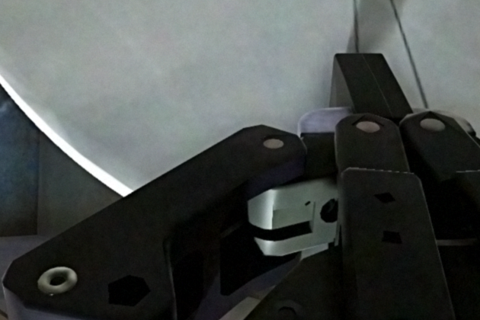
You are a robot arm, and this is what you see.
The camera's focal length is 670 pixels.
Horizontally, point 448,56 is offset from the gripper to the right.
